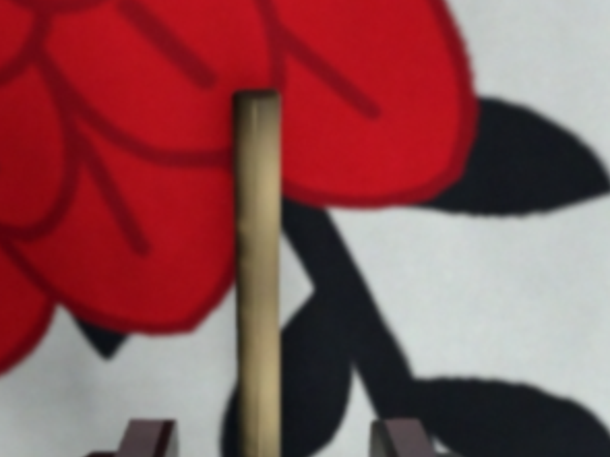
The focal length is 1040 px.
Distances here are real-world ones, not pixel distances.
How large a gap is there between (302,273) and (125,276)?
1.15 inches

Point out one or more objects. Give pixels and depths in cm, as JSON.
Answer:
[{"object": "wooden stick", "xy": [251, 106], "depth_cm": 15.4}]

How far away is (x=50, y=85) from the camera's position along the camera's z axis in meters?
0.152

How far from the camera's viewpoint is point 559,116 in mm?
162

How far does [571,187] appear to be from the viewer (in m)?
0.167

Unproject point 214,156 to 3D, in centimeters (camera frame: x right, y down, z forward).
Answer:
(-1.4, -1.1, 16.0)

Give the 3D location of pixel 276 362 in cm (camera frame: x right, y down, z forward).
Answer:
(-0.5, 2.3, 17.5)

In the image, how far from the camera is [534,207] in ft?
0.554

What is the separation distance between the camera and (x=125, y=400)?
17.9cm

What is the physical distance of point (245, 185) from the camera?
16.0 centimetres

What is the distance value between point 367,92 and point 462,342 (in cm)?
4.8

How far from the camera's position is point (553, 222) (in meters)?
0.170

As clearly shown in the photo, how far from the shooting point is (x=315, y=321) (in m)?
0.176

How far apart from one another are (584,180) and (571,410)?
0.146ft
